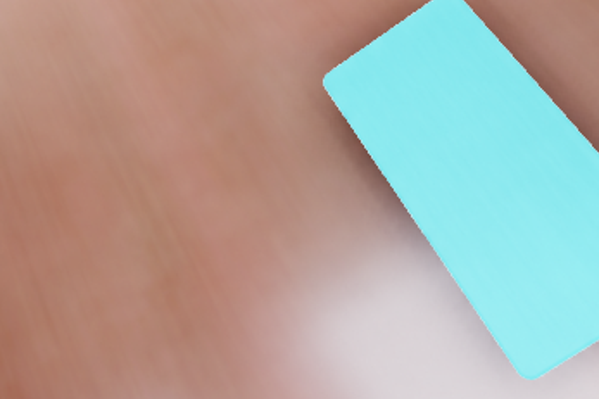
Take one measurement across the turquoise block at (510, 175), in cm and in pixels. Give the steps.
True size ~ 2.8 cm
Endpoints: (424, 235), (577, 129)
Size in pixels = sqrt((577 - 424)**2 + (235 - 129)**2) = 186 px
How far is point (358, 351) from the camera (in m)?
0.088
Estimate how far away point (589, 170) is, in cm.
7.3
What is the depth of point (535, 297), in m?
0.070
